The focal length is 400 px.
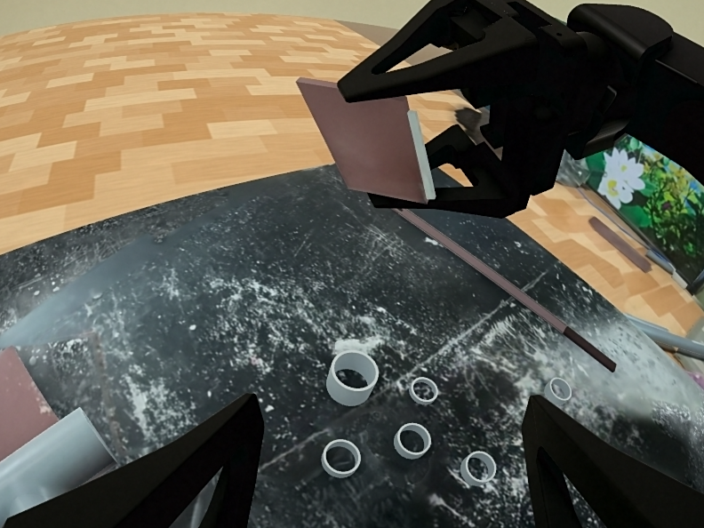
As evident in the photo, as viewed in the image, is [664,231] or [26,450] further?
[664,231]

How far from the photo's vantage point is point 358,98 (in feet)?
0.501

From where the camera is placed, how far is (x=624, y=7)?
0.166m

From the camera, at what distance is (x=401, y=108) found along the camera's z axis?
0.508 ft

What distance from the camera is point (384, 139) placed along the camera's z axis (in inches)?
6.92

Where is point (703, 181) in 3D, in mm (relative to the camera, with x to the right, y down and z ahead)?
(199, -49, 164)

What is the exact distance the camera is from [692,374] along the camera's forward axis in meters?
0.567

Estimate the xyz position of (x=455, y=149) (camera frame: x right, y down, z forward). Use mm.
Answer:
(61, -68, 227)

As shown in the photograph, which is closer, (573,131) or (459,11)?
(459,11)

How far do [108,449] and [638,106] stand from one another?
347 mm

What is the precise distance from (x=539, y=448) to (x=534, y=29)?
17.3 cm

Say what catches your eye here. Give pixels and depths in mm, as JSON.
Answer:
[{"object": "reddish-brown rectangular plate", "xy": [385, 157], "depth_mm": 187}, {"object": "long mauve-brown strip", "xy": [562, 324], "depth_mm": 316}]

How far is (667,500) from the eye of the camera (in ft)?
0.140

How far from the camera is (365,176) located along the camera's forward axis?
208mm

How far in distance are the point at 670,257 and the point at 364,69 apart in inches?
47.77

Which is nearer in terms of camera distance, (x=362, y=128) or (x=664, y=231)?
(x=362, y=128)

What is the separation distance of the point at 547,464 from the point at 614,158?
1287 millimetres

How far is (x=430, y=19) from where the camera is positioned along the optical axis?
15.5 centimetres
